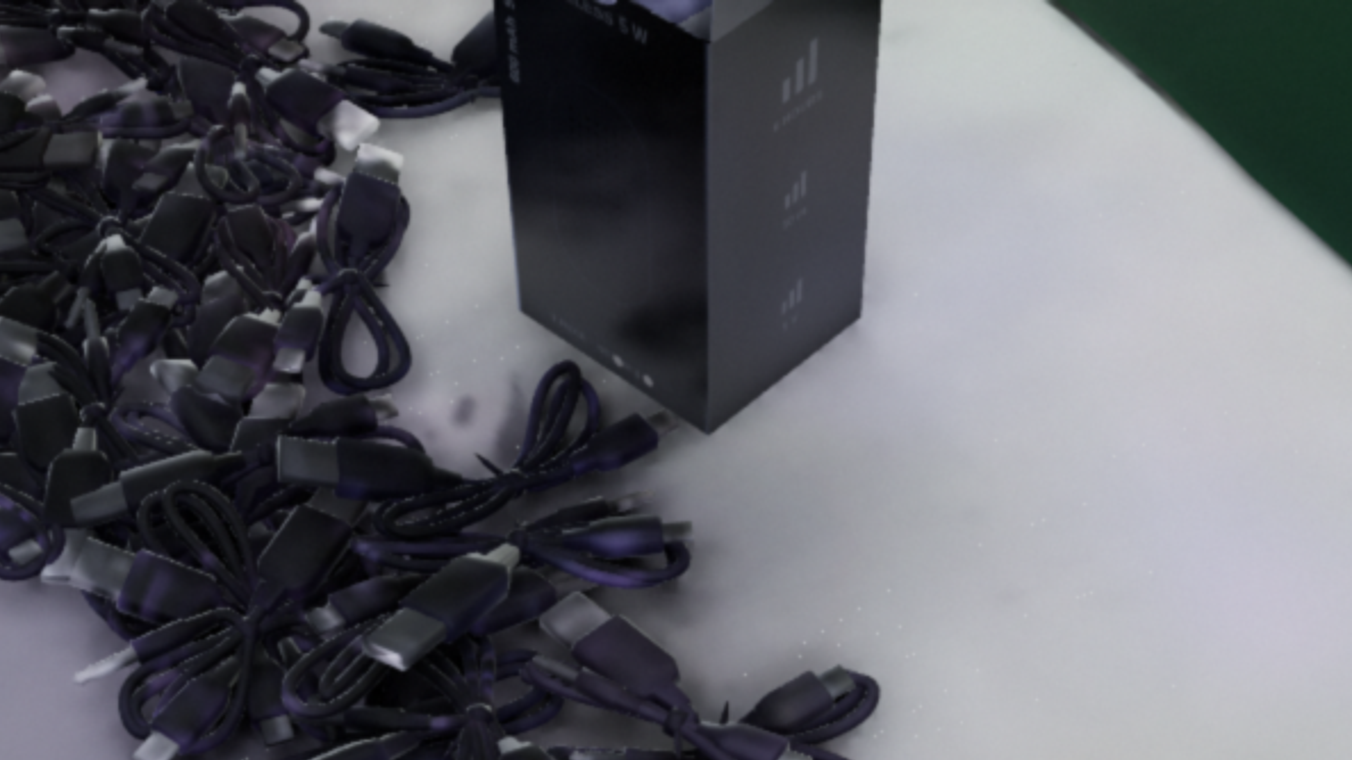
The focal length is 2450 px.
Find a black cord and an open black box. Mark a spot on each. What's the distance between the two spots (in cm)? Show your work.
Black cord: pixel (633, 683), depth ≈ 53.4 cm
Open black box: pixel (686, 269), depth ≈ 56.0 cm
Difference in the image plane ≈ 9.6 cm
Depth difference = 56.0 - 53.4 = 2.6 cm
Straight-line distance = sqrt(difference in the image plane^2 + depth difference^2) = sqrt(9.6^2 + 2.6^2) = 9.9 cm
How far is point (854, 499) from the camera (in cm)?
58.0
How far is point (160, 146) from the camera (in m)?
0.670
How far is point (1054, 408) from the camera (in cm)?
59.3
